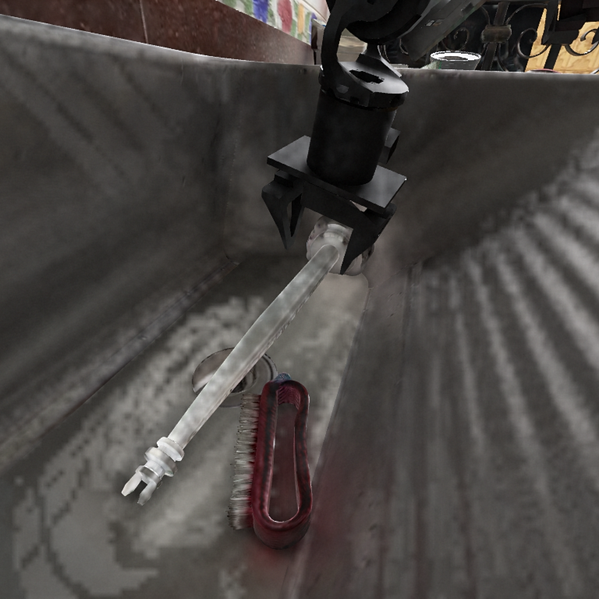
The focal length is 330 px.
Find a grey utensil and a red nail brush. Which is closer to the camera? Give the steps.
Grey utensil: pixel (332, 247), depth: about 38.1 cm
Red nail brush: pixel (256, 499), depth: about 16.5 cm
Depths: 16.5 < 38.1
Closer to the camera: red nail brush
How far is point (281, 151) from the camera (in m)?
0.272
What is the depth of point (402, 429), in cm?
18.4
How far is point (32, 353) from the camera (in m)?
0.216
